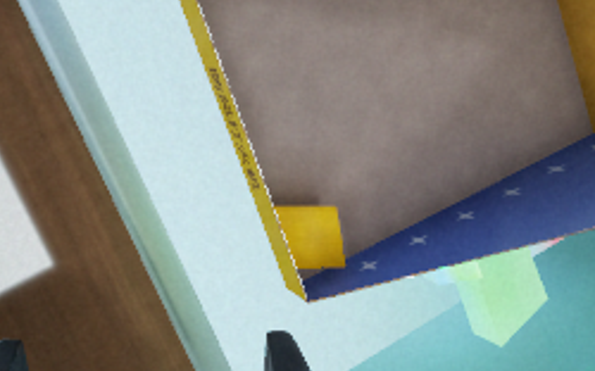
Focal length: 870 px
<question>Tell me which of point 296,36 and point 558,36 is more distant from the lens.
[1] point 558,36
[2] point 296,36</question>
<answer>[1] point 558,36</answer>
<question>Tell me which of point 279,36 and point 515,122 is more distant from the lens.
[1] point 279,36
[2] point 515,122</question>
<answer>[2] point 515,122</answer>
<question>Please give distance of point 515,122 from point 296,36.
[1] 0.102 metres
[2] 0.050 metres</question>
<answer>[1] 0.102 metres</answer>
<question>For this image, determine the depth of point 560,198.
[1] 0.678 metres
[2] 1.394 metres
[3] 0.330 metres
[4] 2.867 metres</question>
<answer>[3] 0.330 metres</answer>
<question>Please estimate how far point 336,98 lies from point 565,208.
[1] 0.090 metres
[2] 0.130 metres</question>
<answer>[1] 0.090 metres</answer>
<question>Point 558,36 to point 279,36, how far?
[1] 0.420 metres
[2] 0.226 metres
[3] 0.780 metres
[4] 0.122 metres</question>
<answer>[4] 0.122 metres</answer>
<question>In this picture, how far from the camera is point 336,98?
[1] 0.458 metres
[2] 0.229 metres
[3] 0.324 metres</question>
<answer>[3] 0.324 metres</answer>
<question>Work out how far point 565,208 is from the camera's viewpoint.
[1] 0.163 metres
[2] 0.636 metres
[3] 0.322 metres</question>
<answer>[3] 0.322 metres</answer>
